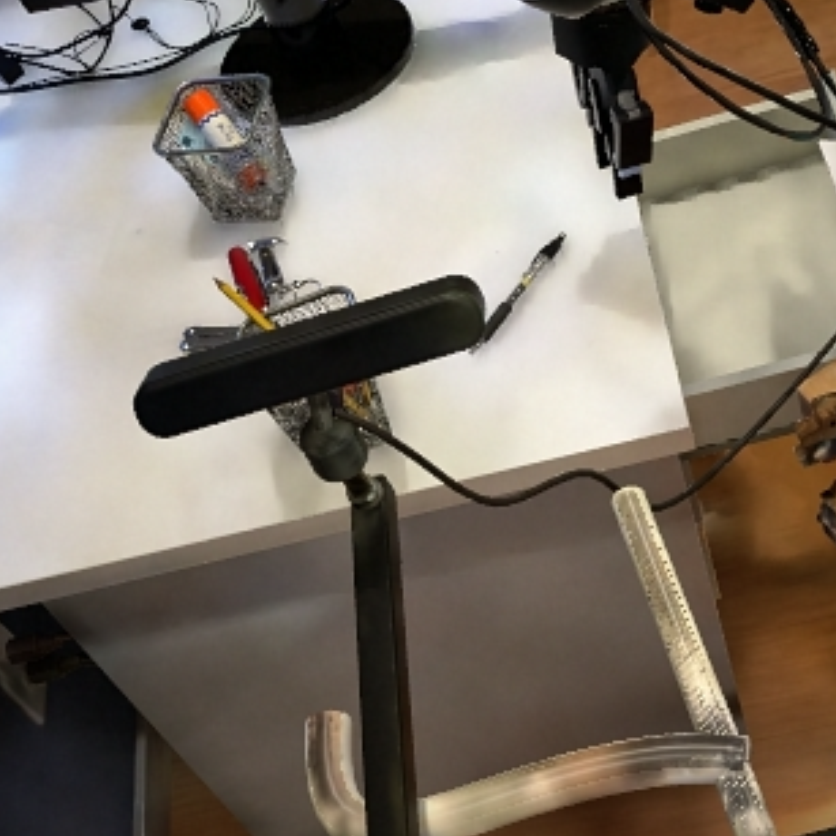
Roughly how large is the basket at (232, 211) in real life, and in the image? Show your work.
Physical size ≈ 13.9 cm
Opposite edges: (202, 76), (241, 222)
Size in pixels = √((241 - 202)² + (222 - 76)²) = 151 px
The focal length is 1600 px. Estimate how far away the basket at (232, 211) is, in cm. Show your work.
Distance from the camera = focal length × physical size / size in pixels = 1600 × 13.9 / 151 = 147.3 cm
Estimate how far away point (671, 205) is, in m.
1.579
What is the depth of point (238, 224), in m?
1.506
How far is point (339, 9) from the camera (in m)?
1.596
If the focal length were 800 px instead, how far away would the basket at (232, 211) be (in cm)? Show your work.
Distance from the camera = focal length × physical size / size in pixels = 800 × 13.9 / 151 = 73.6 cm
